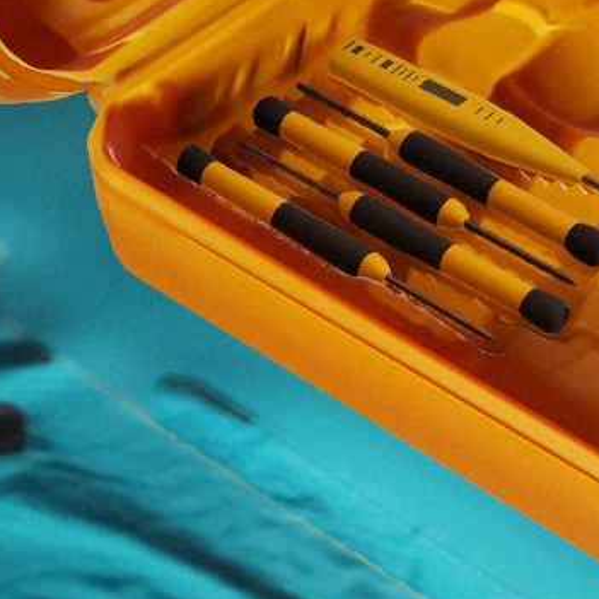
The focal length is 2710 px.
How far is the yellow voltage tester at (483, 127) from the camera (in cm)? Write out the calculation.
Real span ≈ 1.6 cm
Edges: (473, 149), (495, 105)
Span in pixels = sqrt((495 - 473)^2 + (149 - 105)^2) = 49 px
Distance from the camera = focal length * real span / span in pixels = 2710 * 1.6 / 49 = 88.5 cm
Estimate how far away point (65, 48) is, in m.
0.84
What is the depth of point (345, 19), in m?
0.87
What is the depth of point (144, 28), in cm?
82.6
